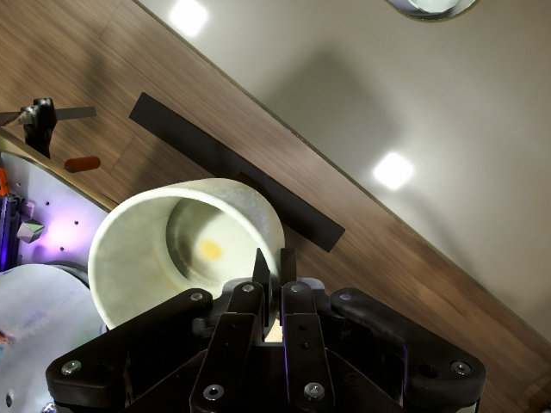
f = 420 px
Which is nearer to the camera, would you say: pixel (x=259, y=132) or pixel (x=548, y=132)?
pixel (x=548, y=132)
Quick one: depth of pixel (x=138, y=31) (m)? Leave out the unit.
1.172
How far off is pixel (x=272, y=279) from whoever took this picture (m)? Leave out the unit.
0.182
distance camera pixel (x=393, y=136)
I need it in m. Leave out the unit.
0.258
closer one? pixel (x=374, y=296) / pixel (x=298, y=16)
pixel (x=298, y=16)
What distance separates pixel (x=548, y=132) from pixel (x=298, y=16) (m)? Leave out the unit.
0.164
